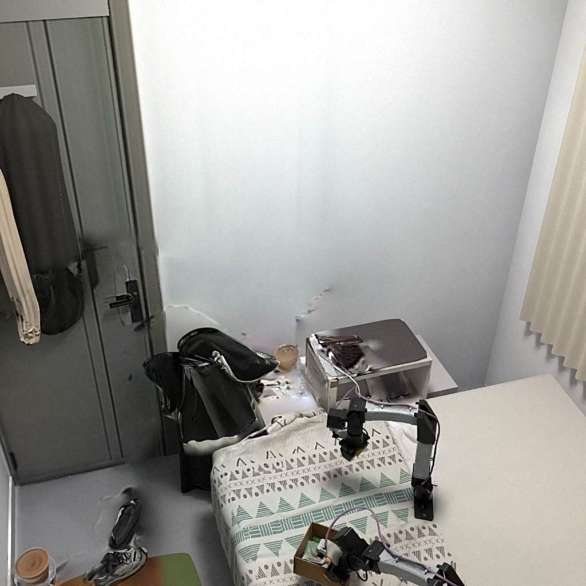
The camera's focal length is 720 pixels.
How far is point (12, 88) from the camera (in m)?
2.328
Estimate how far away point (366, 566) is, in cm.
206.6
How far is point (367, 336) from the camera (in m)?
3.130
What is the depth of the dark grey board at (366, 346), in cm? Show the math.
Physical size ≈ 45.3 cm
Edges: (317, 356), (415, 337)
Size in the image = √((415 − 317)² + (356 − 337)²) = 100 px
Depth = focal length × physical size / size in the image = 720 × 45.3 / 100 = 326.2 cm
